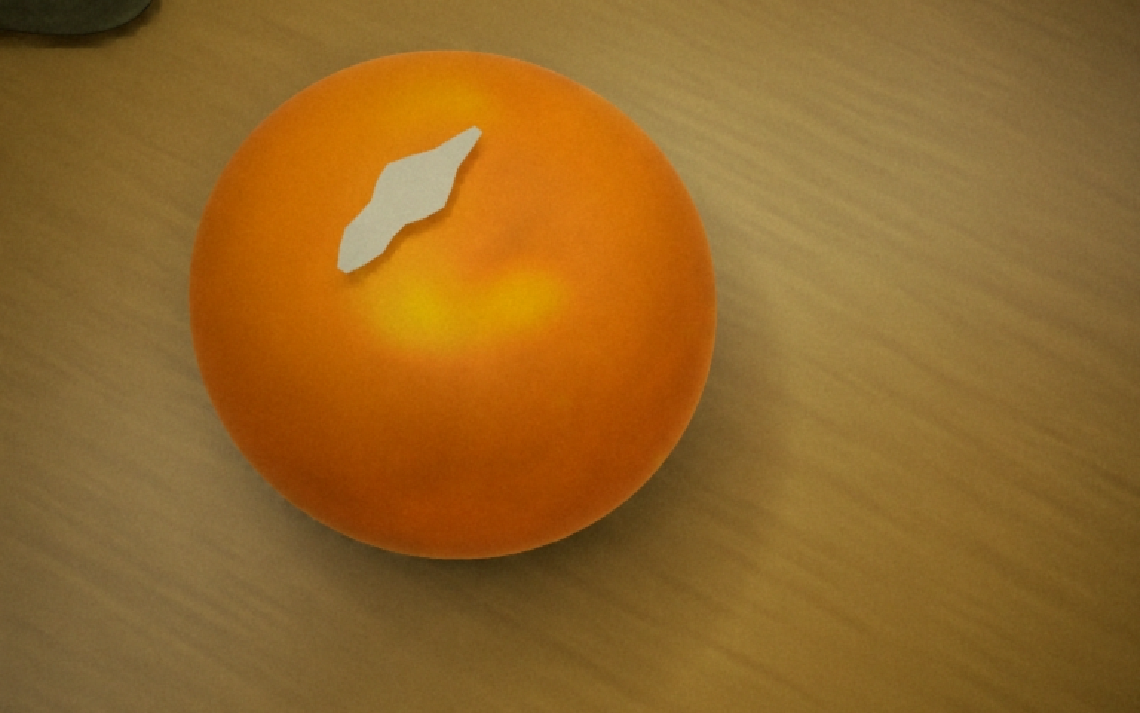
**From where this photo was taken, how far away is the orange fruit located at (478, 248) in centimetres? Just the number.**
27.1

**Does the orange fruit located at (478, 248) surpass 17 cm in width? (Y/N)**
N

